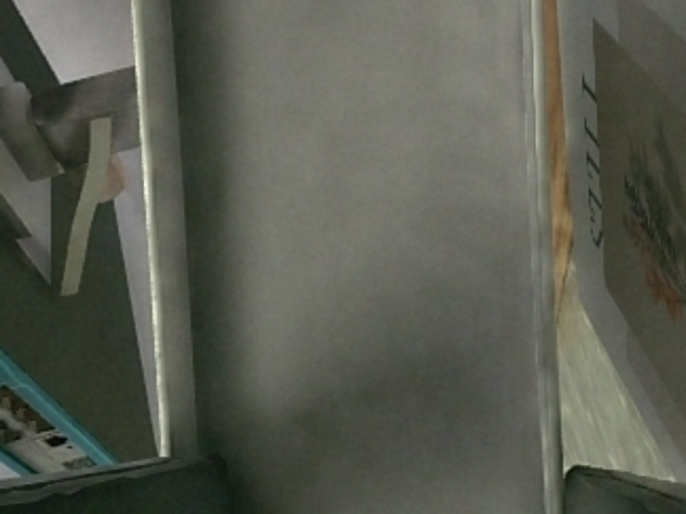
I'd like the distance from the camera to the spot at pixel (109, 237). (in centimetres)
Approximately 66 centimetres.
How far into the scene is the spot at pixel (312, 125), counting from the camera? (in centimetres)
It's 10 centimetres away.
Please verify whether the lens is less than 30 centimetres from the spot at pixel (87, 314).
no
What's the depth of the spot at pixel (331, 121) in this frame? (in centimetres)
It's about 10 centimetres away.
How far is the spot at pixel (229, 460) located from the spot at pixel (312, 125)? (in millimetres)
My estimate is 38 millimetres.
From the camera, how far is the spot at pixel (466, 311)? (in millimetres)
It's roughly 96 millimetres from the lens.
